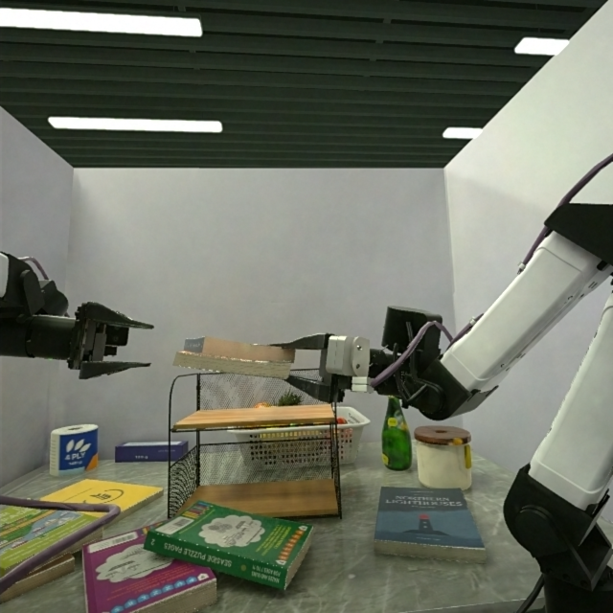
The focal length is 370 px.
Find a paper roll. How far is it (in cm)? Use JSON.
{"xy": [72, 441], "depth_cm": 92.7}
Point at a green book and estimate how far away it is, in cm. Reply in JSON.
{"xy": [234, 532], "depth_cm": 53.0}
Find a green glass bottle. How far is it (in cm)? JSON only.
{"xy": [402, 457], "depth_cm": 85.0}
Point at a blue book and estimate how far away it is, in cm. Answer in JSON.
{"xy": [432, 537], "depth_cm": 53.0}
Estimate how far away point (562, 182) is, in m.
0.748
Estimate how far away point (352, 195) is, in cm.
120.8
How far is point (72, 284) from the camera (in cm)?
110.7
